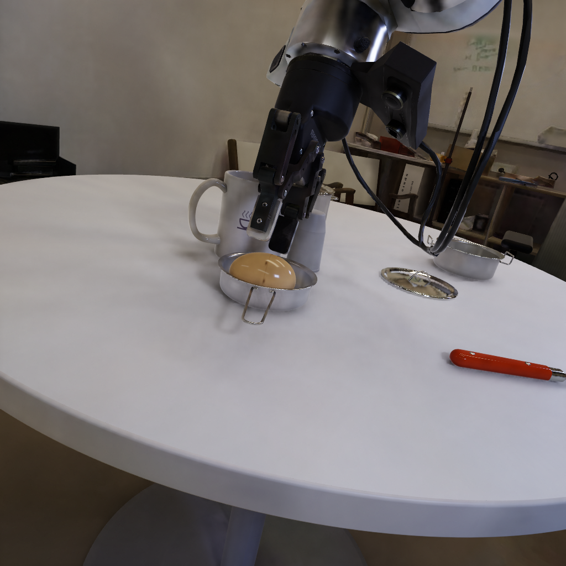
(1) Is the fork seen at 512,369 further away from the camera than the open silver pot seen at 472,253? Answer yes or no.
Solution: No
(2) Judging from the image, how far is the fork seen at 512,369 from the silver lid seen at 400,277?
Solution: Approximately 221 mm
(3) Need to know the nearer one: the silver lid seen at 400,277 or point 189,269.
Solution: Point 189,269
(4) What's the distance to point 80,308 from the camera position?
Solution: Approximately 342 mm
(5) Point 229,81 nearer to the lens than the small silver pan seen at 278,302? Answer yes or no.
Solution: No
